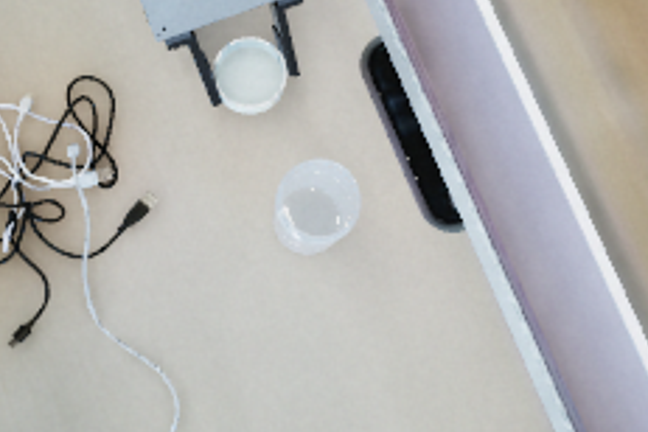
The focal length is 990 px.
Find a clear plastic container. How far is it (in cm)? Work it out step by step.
Pixel: (301, 223)
Endpoints: (275, 225), (355, 185)
Size in pixels = sqrt((355 - 275)^2 + (225 - 185)^2) = 89 px
Real size ≈ 7.7 cm
Distance = focal length * real size / size in pixels = 990 * 7.7 / 89 = 85.7 cm
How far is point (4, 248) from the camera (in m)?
0.901
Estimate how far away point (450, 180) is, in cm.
89.3
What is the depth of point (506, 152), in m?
0.753
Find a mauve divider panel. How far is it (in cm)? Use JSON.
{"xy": [638, 396], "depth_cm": 68.1}
